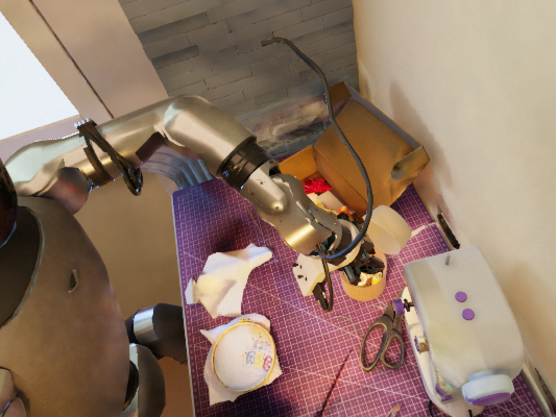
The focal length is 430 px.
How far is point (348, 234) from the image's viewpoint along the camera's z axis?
541mm

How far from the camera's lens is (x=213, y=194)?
0.874 metres

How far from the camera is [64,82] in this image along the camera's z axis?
0.809 m

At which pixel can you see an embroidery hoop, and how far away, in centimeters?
(249, 367), 63.8 centimeters

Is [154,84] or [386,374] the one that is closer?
[386,374]

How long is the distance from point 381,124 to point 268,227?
10.68 inches

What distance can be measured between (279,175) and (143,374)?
0.415 meters

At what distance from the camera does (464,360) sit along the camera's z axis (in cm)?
44.0

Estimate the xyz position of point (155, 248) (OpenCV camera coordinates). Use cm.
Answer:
(-35.6, 11.7, 127.0)

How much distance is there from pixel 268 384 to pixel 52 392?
0.306 meters

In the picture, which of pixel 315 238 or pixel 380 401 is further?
pixel 380 401

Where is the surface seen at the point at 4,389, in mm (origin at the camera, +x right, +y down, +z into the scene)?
(-218, 145, 352)

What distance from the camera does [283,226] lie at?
49.8 centimetres

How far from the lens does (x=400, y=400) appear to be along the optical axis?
58.1 cm

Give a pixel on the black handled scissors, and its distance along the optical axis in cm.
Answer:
(388, 319), 63.5 cm

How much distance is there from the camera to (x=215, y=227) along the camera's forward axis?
0.823 meters

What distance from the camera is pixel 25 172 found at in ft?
1.583

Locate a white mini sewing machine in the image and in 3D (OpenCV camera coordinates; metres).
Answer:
(462, 294), at (0.196, 0.091, 0.452)

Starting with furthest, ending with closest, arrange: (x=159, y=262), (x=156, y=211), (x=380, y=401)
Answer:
(x=159, y=262) > (x=156, y=211) > (x=380, y=401)

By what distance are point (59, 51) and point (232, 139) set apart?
1.519 feet
